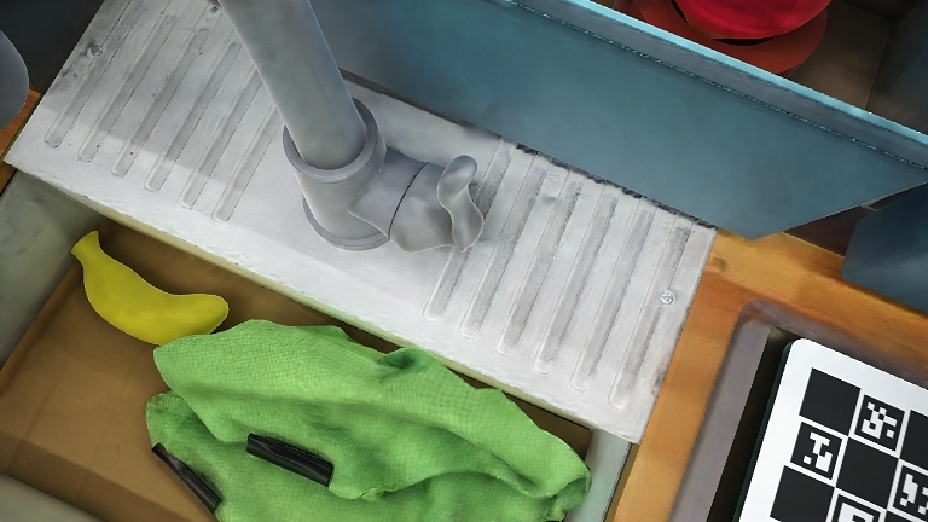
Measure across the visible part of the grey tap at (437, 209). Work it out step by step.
True span ≈ 3.2 cm
Endpoints: (437, 164), (437, 246)
Span in pixels = 246 - 164 = 82 px
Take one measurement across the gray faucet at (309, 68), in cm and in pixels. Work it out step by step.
True span ≈ 2.1 cm
Endpoints: (268, 90), (333, 56)
Span in pixels = √((333 - 268)² + (90 - 56)²) = 73 px
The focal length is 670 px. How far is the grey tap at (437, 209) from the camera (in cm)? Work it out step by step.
Distance = focal length × true span / span in pixels = 670 × 3.2 / 82 = 26.1 cm
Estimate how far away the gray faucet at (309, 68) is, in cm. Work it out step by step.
Distance = focal length × true span / span in pixels = 670 × 2.1 / 73 = 19.3 cm
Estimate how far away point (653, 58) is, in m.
0.171
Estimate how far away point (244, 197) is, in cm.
31.5
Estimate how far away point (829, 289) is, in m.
0.309
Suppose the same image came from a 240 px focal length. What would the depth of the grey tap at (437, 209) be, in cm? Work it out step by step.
Distance = focal length × true span / span in pixels = 240 × 3.2 / 82 = 9.4 cm
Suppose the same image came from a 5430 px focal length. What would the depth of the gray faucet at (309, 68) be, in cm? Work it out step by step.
Distance = focal length × true span / span in pixels = 5430 × 2.1 / 73 = 156.2 cm
